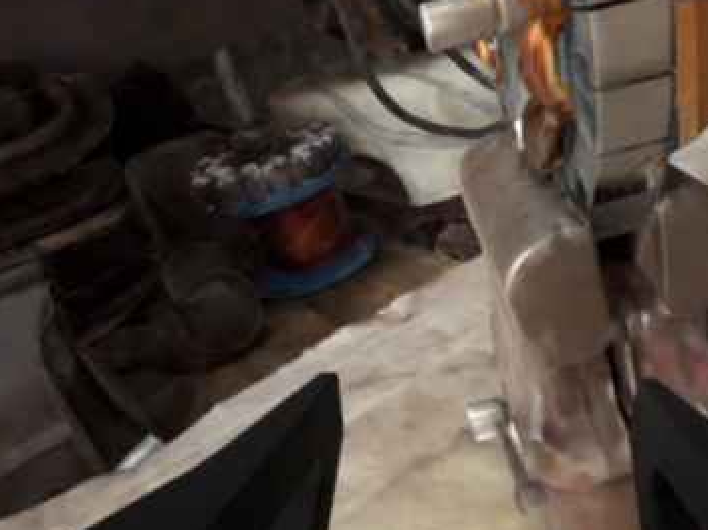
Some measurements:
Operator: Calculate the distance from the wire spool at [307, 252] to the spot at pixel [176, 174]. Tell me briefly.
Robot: About 16.2 centimetres.
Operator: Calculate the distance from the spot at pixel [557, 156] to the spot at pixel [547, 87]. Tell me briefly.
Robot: About 2.5 centimetres.
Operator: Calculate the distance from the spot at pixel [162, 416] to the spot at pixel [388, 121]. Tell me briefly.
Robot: About 33.4 centimetres.
